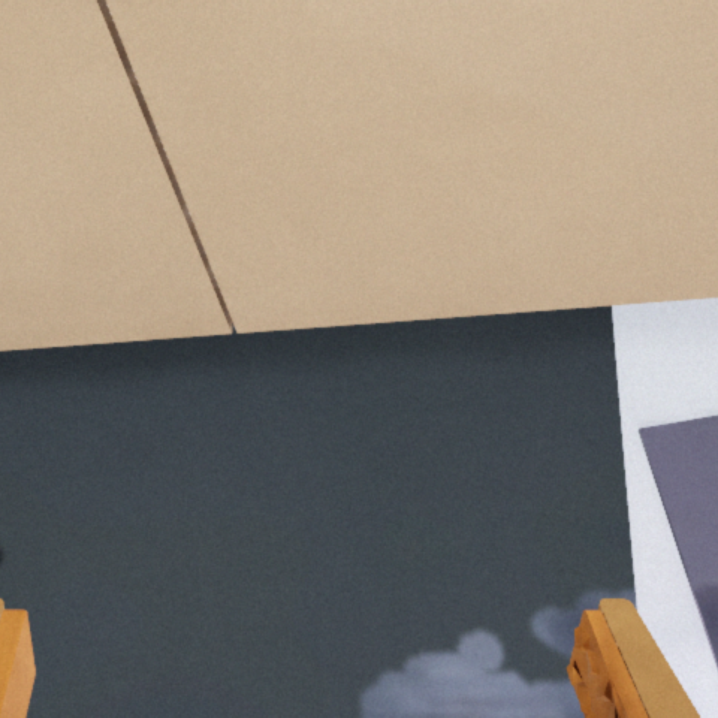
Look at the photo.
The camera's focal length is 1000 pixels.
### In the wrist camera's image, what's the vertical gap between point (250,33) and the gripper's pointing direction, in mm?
1 mm up

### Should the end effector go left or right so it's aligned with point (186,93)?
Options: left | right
left

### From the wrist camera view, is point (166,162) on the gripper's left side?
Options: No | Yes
Yes

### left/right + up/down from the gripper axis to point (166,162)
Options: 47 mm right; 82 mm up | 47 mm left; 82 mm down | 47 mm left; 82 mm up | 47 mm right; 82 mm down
47 mm left; 82 mm down

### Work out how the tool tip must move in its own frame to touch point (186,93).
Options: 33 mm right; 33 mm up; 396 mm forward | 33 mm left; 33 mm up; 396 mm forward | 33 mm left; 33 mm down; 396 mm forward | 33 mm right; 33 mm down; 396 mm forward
33 mm left; 33 mm down; 396 mm forward

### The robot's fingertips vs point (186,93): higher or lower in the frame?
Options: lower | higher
lower

